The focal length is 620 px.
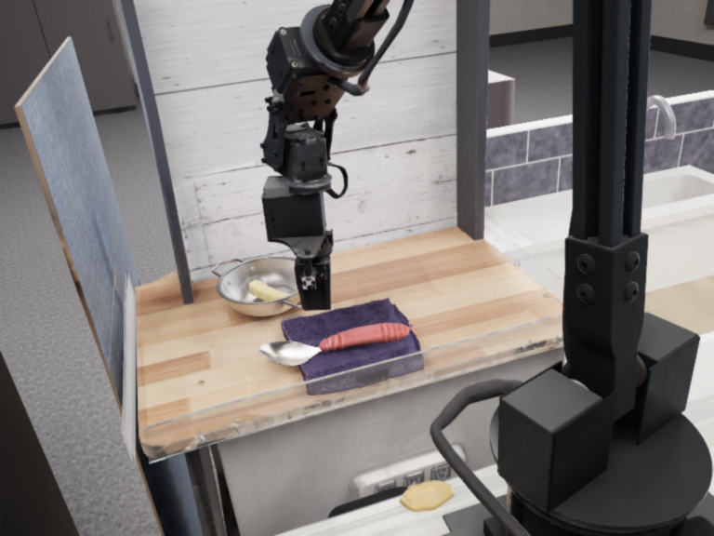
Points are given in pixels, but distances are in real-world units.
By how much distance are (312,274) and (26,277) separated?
1924mm

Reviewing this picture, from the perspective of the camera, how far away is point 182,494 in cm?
90.4

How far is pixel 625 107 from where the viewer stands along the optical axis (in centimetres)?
23.3

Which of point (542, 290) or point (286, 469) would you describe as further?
point (542, 290)

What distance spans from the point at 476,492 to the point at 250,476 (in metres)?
0.298

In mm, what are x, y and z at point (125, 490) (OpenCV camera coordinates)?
(-456, 438, 1222)

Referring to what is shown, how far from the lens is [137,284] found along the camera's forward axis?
2.999 feet

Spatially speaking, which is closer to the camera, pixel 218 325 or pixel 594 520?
pixel 594 520

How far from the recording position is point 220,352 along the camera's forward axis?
1.874ft

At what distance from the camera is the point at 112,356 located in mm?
577

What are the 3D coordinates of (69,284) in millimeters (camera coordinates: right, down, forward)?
(-931, 53, 2008)

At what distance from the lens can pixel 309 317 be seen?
0.591 meters

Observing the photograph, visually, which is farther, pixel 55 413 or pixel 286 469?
pixel 55 413

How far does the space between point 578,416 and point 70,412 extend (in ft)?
4.695

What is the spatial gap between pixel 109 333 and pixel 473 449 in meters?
0.370

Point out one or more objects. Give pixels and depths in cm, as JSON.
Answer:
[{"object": "spoon", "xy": [398, 330], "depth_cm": 54.1}]

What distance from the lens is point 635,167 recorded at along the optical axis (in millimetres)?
247

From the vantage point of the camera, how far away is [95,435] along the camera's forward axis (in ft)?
4.485
